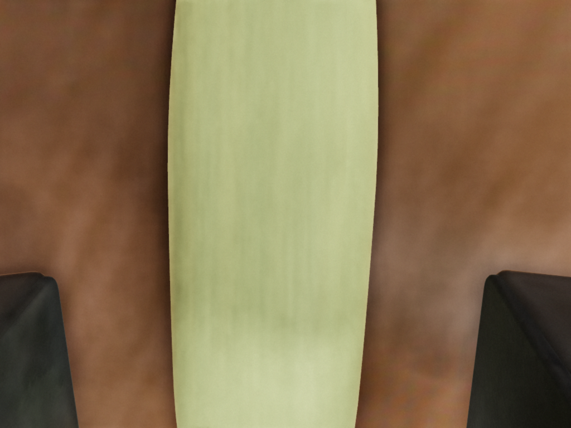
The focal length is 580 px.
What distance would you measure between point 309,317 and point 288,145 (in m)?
0.02

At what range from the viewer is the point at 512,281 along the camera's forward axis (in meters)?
0.06

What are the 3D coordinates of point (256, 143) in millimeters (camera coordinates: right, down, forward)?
(-3, -6, 53)

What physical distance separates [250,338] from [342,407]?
0.047 ft

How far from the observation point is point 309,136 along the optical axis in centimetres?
5.3

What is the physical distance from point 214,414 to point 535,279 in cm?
3.8

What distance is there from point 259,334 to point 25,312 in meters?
0.02

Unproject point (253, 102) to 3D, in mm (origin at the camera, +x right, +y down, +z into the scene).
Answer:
(-3, -10, 52)

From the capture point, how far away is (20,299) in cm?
6.1

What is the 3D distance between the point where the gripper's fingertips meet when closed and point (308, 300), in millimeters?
20

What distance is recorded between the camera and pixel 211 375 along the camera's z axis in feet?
0.21

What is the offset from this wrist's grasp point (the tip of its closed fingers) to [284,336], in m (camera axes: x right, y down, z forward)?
(0.002, -0.006, -0.015)

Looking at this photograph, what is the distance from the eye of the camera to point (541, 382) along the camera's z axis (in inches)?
2.00

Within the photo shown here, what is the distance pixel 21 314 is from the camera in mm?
59

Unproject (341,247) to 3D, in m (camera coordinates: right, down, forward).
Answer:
(0.006, 0.003, 0.058)

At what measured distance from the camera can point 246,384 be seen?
2.46 inches

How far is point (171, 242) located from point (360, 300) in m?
0.02

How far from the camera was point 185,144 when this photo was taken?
2.22 inches

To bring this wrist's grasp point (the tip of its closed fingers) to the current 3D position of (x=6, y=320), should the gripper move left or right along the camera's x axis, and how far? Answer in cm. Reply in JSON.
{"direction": "left", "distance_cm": 2.5}

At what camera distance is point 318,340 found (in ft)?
0.20
